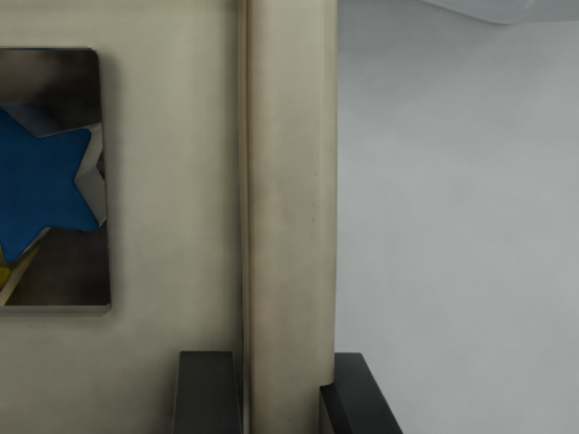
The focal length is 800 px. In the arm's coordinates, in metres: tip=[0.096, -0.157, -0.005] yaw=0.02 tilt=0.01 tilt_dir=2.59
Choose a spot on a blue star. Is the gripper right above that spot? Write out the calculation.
Blue star: pixel (14, 182)
Where the gripper would land: (265, 413)
Error right in the image ~ -0.054 m
Error up in the image ~ 0.023 m
Image right, in the arm's axes = (cos(yaw), sin(yaw)) = (cos(0.02), sin(0.02)) = (1.000, 0.020)
Image up, in the arm's axes = (-sin(yaw), cos(yaw)) = (-0.020, 1.000)
Move = error right * image right + error up * image up = -0.054 * (1.000, 0.020) + 0.023 * (-0.020, 1.000) = (-0.054, 0.022) m
Goal = tip + move = (0.096, -0.157) + (-0.054, 0.022) = (0.042, -0.135) m
Distance to move = sqrt((-0.054)**2 + 0.022**2) = 0.058 m
Lined up (within 0.02 m)? 0.058 >= 0.02, so no
